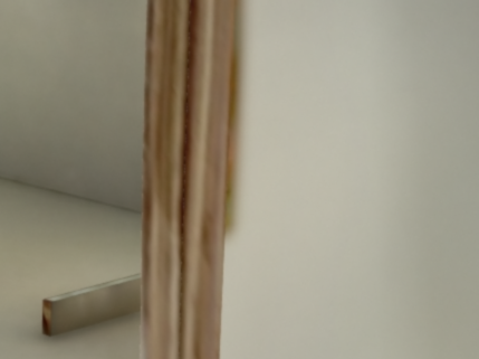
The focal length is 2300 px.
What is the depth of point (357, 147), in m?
0.90
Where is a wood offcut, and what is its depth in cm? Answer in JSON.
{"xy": [93, 298], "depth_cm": 129.8}
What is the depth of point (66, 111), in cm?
161.3
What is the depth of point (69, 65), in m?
1.60
